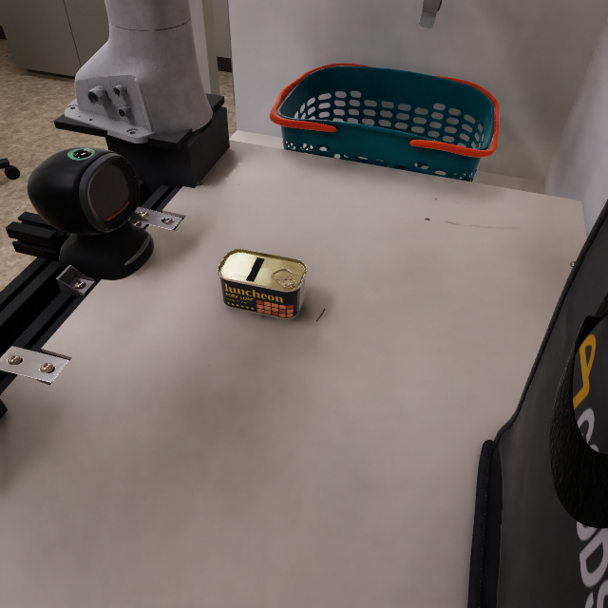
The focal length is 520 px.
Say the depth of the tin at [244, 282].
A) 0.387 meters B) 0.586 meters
B
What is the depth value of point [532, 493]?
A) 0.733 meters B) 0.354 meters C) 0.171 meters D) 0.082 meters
B
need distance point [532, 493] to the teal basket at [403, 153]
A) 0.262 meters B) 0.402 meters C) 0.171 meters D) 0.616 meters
D
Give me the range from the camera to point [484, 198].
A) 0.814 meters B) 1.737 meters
A
